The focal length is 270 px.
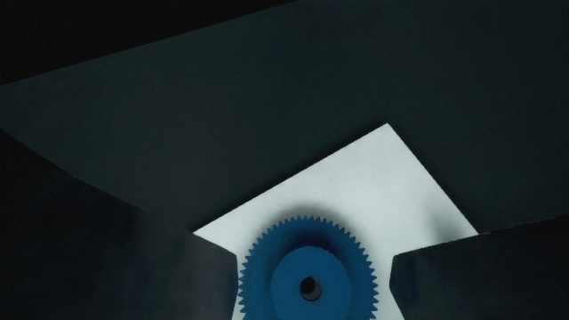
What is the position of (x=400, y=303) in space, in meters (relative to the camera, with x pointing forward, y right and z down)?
(0.073, 0.032, 0.039)

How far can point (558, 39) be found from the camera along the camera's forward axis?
0.19m

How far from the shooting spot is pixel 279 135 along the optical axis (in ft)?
0.54

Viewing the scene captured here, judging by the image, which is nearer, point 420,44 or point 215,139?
point 215,139

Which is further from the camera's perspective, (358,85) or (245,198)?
(358,85)

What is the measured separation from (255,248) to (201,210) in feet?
0.14

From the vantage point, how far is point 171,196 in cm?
14.9

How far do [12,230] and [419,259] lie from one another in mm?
70

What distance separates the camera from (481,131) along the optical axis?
166mm

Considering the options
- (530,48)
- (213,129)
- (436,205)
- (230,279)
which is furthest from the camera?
(530,48)

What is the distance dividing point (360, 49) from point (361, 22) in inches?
0.99

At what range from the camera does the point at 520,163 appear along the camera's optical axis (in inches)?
6.26

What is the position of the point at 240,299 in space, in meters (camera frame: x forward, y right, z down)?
(0.125, -0.021, 0.065)

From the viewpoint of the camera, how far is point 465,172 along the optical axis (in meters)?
0.16

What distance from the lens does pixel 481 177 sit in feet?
0.51

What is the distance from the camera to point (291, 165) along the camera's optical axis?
156mm

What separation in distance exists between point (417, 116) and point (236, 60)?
0.408 feet
